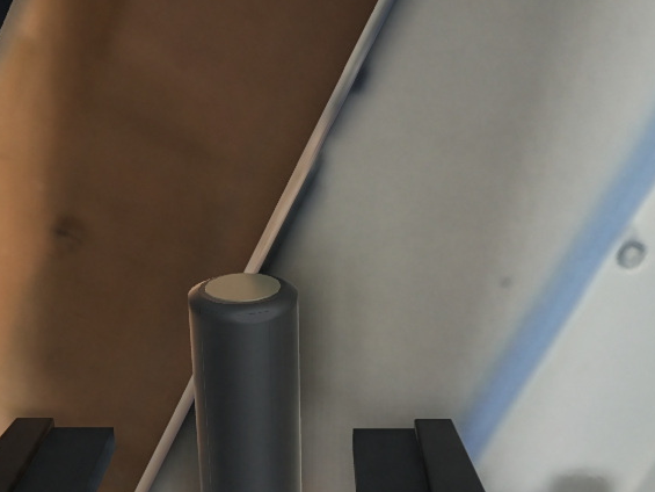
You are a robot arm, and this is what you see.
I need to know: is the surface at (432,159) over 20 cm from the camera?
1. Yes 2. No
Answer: 2.
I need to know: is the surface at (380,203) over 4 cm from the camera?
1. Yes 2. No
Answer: 1.
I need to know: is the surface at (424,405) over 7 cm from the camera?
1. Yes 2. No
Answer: 1.
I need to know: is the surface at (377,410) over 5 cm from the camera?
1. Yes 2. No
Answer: 1.
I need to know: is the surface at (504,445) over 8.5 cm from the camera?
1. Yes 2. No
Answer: 1.
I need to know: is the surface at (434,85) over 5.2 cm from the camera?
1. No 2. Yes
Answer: 2.
